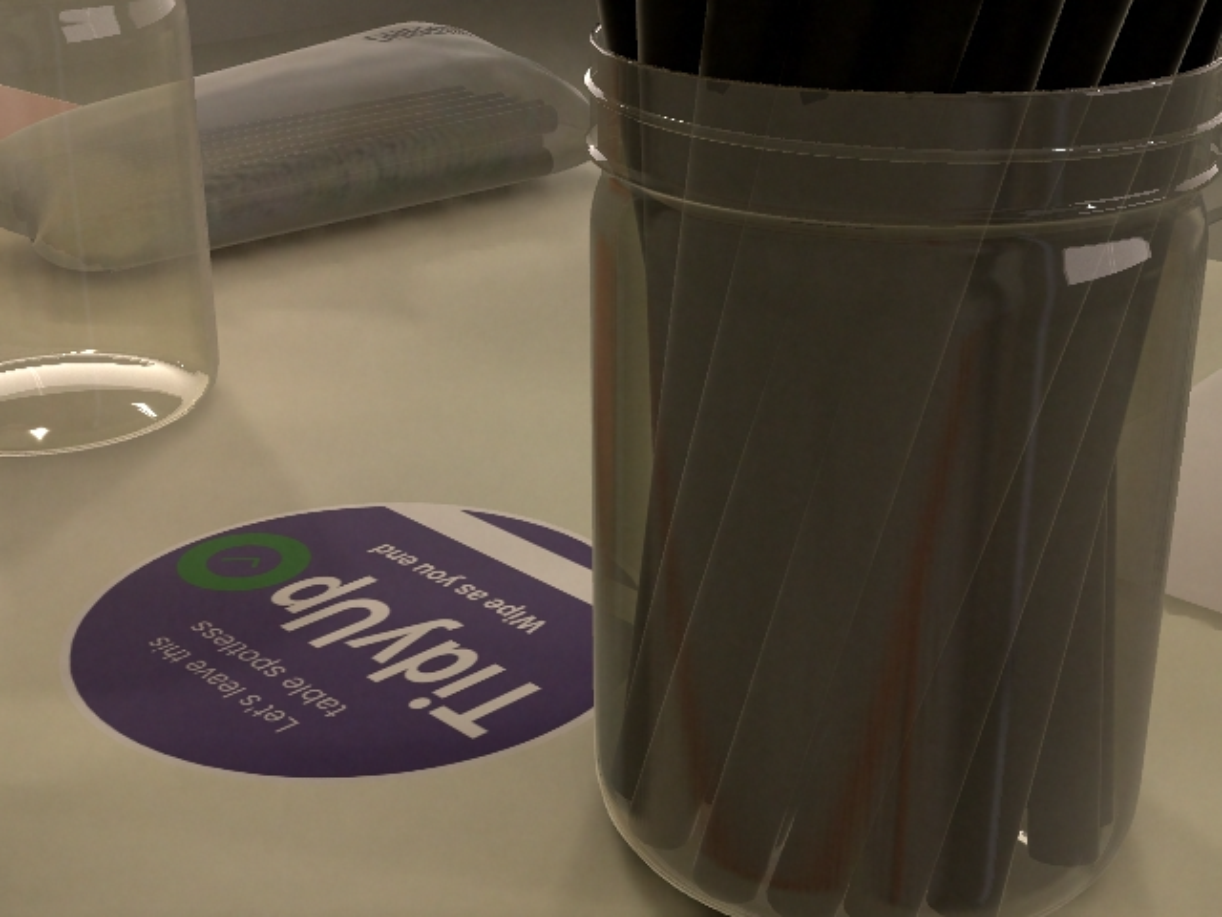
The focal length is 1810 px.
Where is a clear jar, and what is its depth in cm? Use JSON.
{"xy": [896, 681], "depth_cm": 25.9}
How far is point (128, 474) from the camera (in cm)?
46.1
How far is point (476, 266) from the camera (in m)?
0.63
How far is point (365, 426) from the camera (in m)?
0.49
